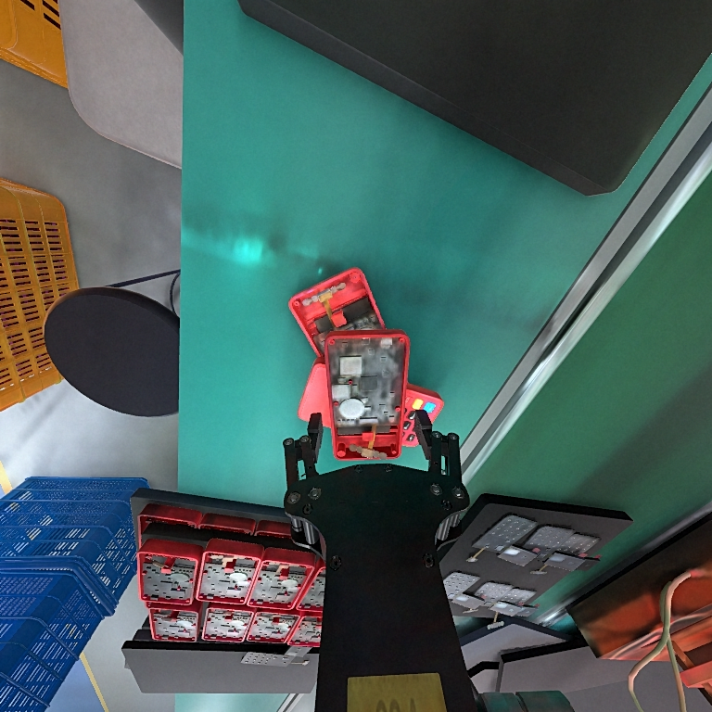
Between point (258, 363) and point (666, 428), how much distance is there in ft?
1.58

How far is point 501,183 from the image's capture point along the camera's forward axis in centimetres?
16.6

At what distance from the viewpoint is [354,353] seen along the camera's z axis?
7.02 inches

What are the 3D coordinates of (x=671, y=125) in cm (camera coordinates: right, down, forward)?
(20.7, -15.1, 15.7)

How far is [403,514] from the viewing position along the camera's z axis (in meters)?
0.11

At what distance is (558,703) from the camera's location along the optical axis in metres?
0.07

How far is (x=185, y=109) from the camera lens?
0.14m

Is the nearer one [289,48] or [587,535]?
[289,48]

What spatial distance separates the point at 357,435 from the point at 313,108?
9.30 inches

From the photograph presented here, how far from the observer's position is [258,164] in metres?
0.16

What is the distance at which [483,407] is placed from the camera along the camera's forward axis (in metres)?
0.25

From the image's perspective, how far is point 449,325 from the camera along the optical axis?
21.1 centimetres

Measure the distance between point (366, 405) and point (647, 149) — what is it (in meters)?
0.27

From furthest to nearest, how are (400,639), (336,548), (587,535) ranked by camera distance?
(587,535)
(336,548)
(400,639)

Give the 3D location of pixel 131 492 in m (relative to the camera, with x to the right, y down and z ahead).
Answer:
(-1.176, 0.715, 1.247)

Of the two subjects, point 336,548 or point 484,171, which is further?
point 484,171

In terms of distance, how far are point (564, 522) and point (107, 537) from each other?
174.8 cm
